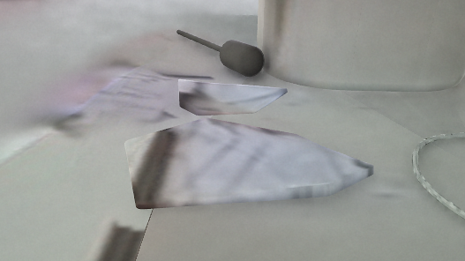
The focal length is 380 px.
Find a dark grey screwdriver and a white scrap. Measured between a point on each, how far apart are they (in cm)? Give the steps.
Dark grey screwdriver: at (234, 56), depth: about 17.5 cm
White scrap: at (275, 165), depth: about 10.5 cm
Offset in the image plane: about 4.5 cm
Depth offset = 17.5 - 10.5 = 7.0 cm
Distance = sqrt(offset in the image plane^2 + depth offset^2) = sqrt(4.5^2 + 7.0^2) = 8.3 cm
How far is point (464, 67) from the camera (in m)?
0.173
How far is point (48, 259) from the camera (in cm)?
7.2
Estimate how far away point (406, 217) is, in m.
0.087
